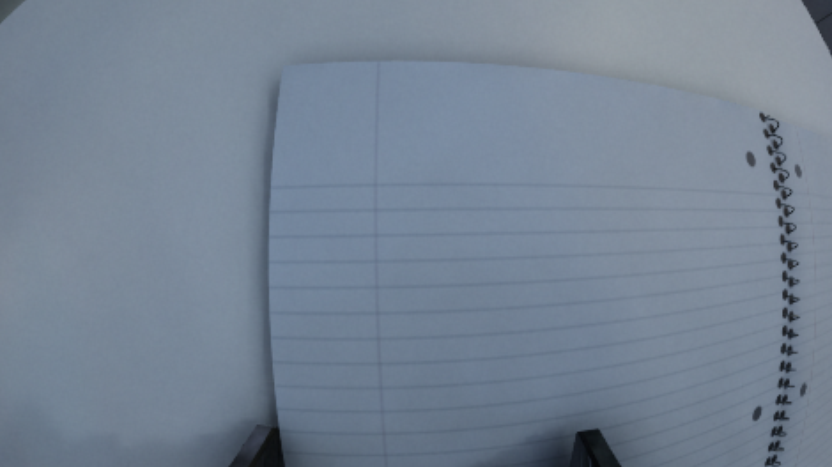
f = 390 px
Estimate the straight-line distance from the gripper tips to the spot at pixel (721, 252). approx. 0.123 meters
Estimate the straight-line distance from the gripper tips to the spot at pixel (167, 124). approx. 0.139 meters
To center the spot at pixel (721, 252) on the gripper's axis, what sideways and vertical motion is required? right: 0.108 meters; up: 0.057 meters
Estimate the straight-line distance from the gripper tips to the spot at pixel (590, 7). approx. 0.171 meters
